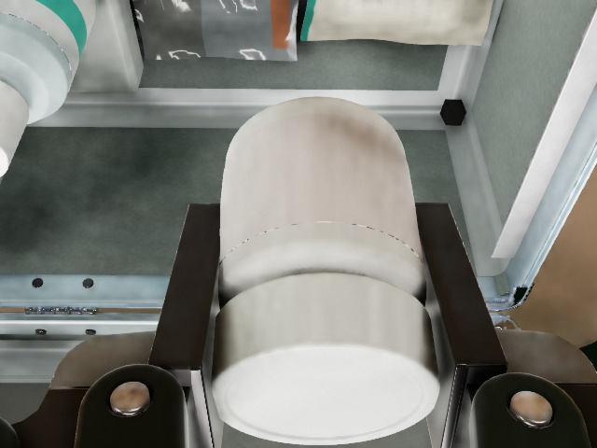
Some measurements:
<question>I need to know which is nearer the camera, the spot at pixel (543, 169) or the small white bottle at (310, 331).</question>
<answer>the small white bottle at (310, 331)</answer>
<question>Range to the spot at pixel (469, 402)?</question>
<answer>76mm</answer>
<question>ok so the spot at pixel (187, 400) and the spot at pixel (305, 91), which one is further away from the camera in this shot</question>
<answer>the spot at pixel (305, 91)</answer>
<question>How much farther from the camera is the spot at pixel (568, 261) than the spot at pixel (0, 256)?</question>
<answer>174mm</answer>
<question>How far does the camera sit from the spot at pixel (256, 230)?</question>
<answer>90mm</answer>
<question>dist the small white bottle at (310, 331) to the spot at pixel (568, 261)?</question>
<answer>415mm</answer>
